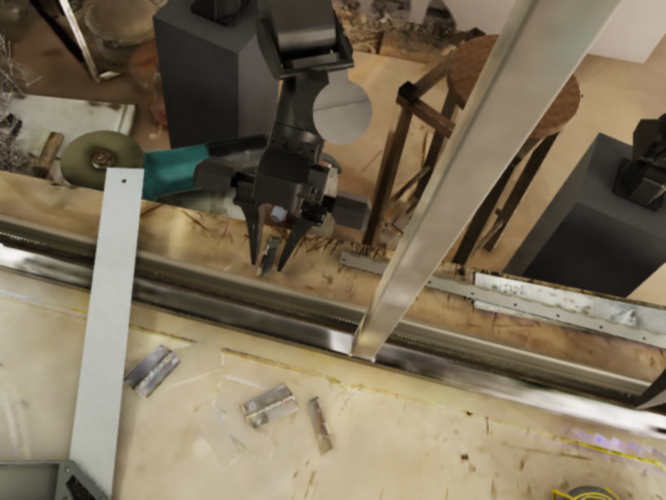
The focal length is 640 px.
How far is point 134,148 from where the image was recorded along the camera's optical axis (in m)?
0.820

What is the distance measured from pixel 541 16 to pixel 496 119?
5.4cm

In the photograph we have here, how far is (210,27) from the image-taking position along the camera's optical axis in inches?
35.86

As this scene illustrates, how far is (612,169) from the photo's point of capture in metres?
0.861

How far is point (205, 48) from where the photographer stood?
2.983 ft

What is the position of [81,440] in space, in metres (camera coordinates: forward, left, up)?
(0.578, 0.229, -0.173)

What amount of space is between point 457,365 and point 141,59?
153.1 centimetres

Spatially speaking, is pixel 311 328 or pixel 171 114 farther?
pixel 171 114

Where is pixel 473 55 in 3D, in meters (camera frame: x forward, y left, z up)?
(1.193, -0.264, 0.363)

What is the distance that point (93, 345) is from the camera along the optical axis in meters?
0.615

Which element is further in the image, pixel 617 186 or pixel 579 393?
pixel 617 186

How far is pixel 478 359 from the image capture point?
0.658 meters

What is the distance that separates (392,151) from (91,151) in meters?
0.656

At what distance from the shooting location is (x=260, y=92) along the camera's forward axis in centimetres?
103.9

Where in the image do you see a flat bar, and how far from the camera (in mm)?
(545, 296), 735 mm

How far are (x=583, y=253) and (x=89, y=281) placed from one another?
0.646m

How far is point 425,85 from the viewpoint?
1205 mm

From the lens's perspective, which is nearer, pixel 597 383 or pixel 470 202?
pixel 470 202
